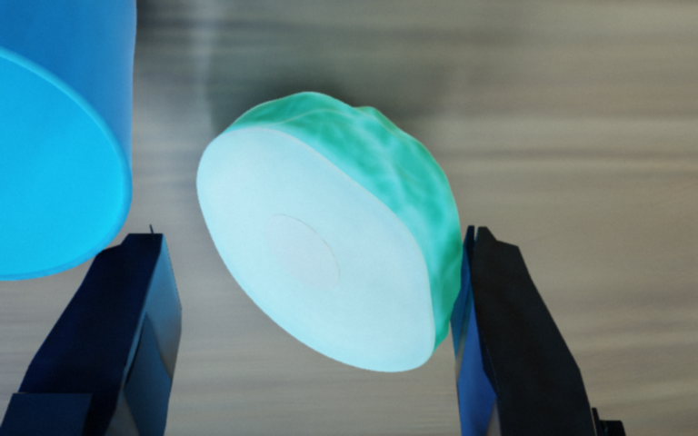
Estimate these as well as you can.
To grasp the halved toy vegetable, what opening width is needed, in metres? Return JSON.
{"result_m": 0.052}

